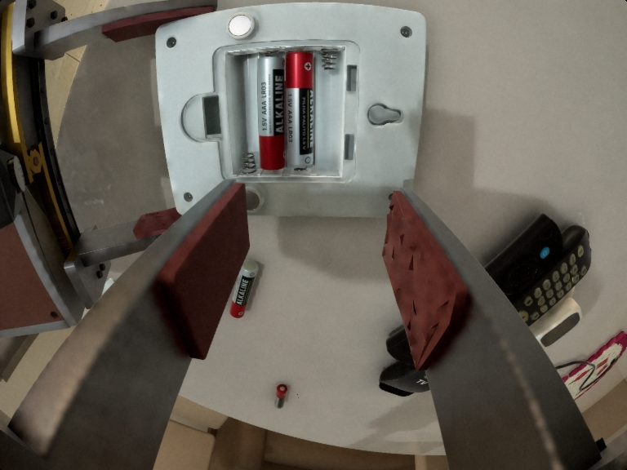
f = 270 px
What is the distance between the camera and the spot at [178, 170]?
Options: 0.025 m | 0.097 m | 0.013 m | 0.049 m
0.097 m

Which is nearer in depth, the large black remote at [552, 282] or the spot at [28, 227]?
Options: the large black remote at [552, 282] | the spot at [28, 227]
the spot at [28, 227]

Give me the depth of the spot at [585, 285].
Options: 0.165 m | 0.268 m
0.165 m

